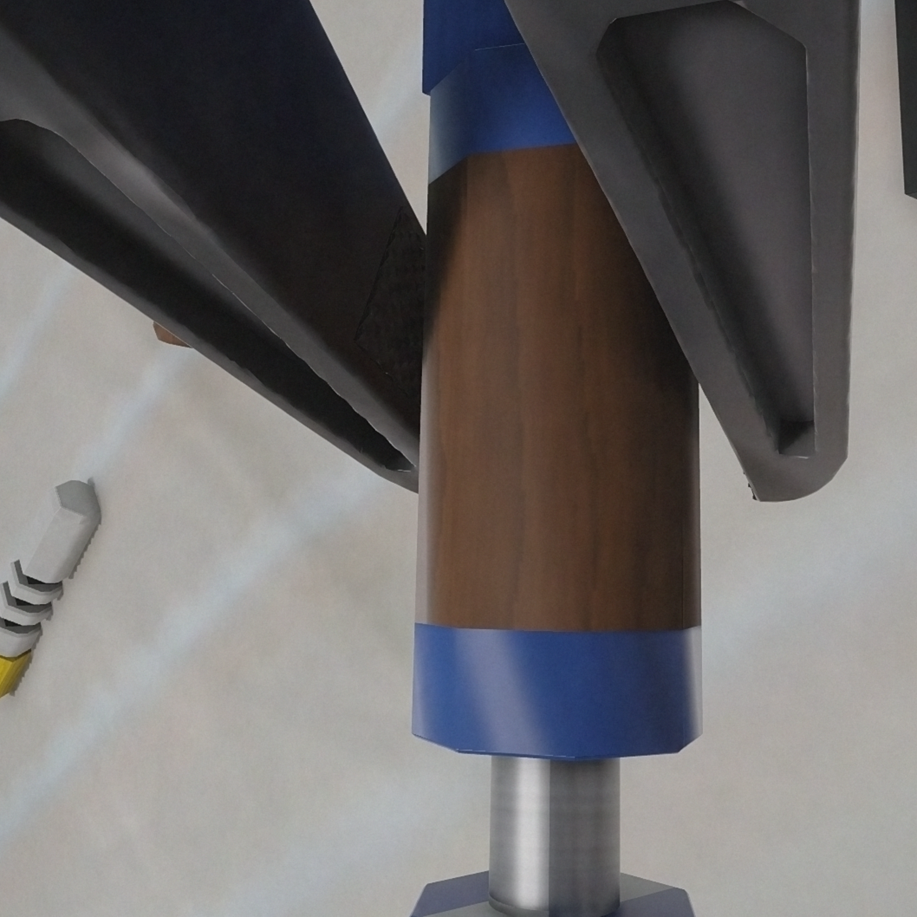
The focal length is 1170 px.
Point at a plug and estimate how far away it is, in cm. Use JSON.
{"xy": [33, 582], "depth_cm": 39.4}
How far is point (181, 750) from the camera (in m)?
0.330
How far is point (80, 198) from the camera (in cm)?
7.3
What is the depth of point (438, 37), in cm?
9.0
